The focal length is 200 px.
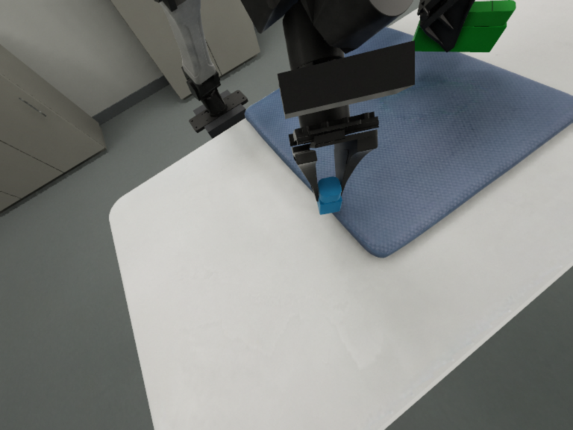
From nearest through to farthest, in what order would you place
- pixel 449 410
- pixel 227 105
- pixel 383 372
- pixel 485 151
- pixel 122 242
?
pixel 383 372 < pixel 485 151 < pixel 122 242 < pixel 227 105 < pixel 449 410

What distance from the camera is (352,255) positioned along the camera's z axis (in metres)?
0.321

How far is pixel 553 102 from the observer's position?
1.113ft

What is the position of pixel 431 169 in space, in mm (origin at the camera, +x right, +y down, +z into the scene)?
(241, -76, 332)

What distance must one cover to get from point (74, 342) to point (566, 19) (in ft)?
7.439

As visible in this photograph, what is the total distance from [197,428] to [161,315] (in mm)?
165

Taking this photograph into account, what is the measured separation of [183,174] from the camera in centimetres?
47.0

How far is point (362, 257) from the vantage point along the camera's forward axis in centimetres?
31.7

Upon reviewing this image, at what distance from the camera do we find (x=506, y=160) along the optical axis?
0.314 metres

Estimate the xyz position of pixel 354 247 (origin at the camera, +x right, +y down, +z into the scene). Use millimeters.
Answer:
(110, 53, 326)

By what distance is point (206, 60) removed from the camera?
469 mm

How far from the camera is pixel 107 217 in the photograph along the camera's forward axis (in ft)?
4.894

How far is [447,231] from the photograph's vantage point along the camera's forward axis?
1.014 feet

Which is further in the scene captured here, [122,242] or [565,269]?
[122,242]

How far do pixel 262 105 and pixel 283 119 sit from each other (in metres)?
0.078

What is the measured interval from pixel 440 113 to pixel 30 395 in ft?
6.973

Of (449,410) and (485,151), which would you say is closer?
(485,151)
